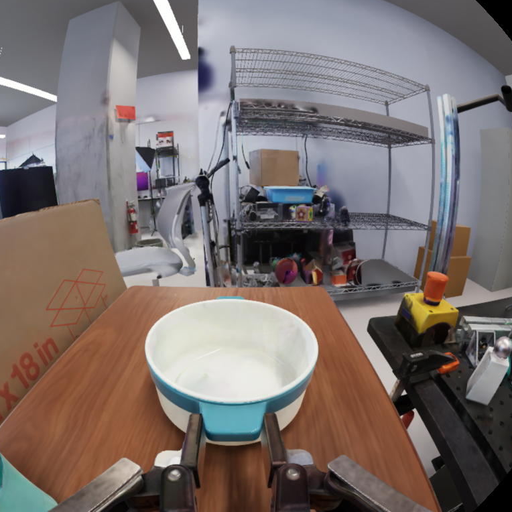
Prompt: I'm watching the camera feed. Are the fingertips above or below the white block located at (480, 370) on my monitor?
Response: In the image, the fingertips are below the white block located at (480, 370).

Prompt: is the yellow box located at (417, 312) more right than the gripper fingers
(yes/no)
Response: Yes.

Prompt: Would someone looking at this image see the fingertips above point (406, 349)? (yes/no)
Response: No.

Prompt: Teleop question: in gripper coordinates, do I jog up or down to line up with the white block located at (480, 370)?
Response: For pointing at the white block located at (480, 370), the required vertical shift in the tool frame is down.

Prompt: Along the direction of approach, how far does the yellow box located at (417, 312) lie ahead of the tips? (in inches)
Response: Projected onto the approach axis, the distance from the fingertips to the yellow box located at (417, 312) comes to 7 inches.

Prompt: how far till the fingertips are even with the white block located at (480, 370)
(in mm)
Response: For the fingertips to be even with the white block located at (480, 370), the arm must advance 30 millimetres.

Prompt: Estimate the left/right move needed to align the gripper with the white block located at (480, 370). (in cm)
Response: Measured sideways from the fingers, the position of the white block located at (480, 370) is 27 centimetres right.

